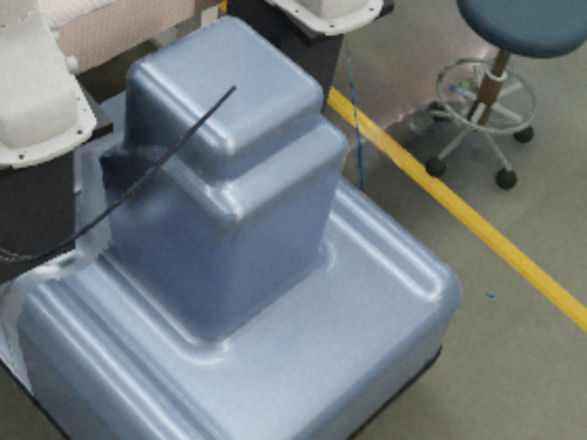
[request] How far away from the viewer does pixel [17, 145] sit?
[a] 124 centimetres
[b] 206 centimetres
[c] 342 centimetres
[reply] a
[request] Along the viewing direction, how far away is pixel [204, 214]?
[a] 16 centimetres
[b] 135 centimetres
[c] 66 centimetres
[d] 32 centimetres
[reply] b
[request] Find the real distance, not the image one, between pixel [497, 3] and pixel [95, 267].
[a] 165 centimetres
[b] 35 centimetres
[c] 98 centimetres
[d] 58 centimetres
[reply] c
